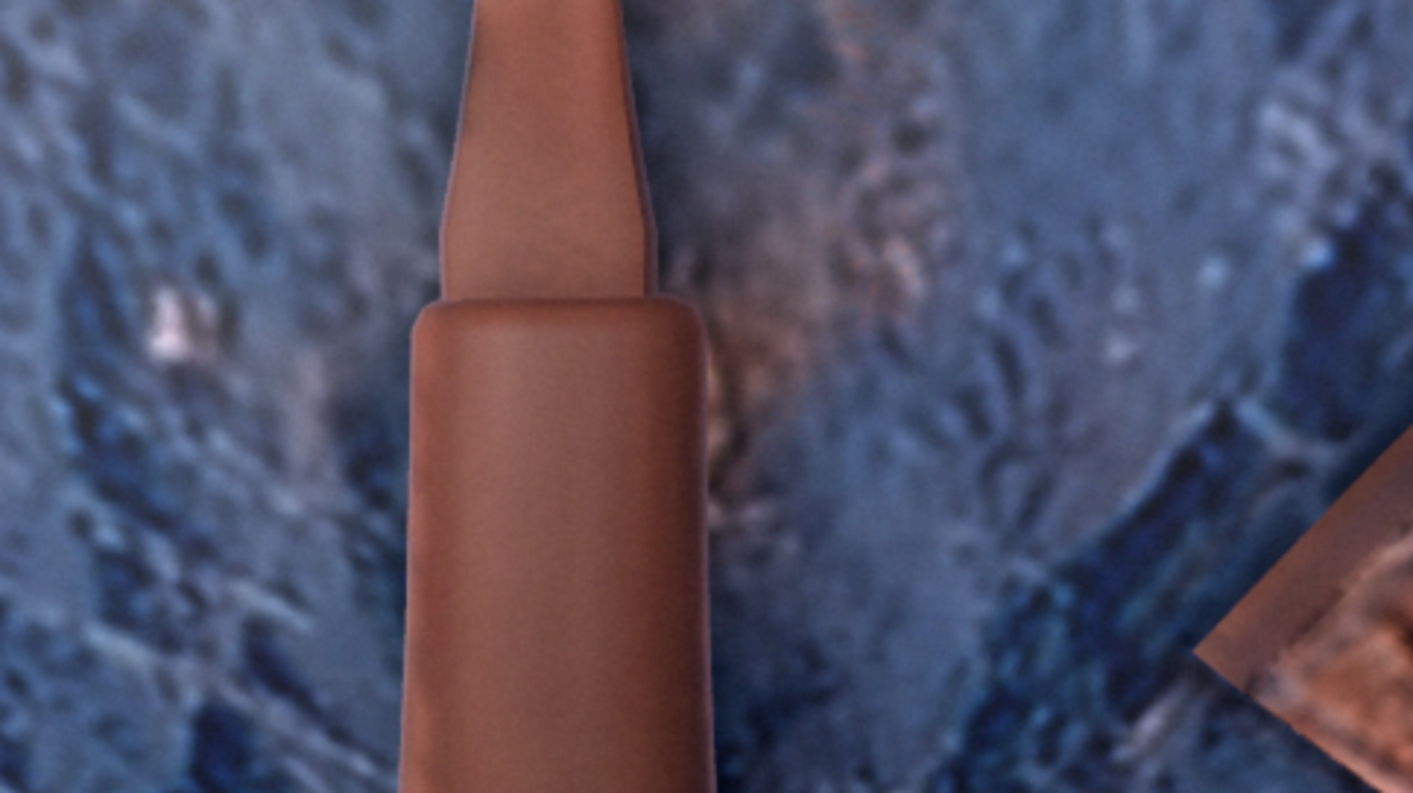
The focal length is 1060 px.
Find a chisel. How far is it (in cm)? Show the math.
Location: (607, 574)
Edge pixels: (407, 553), (707, 553)
Size in the image = 707 - 407 = 300 px
True size ~ 2.7 cm
Distance = focal length * true size / size in the image = 1060 * 2.7 / 300 = 9.5 cm
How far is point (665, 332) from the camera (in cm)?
8.9
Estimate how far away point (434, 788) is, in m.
0.098
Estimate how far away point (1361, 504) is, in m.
0.116
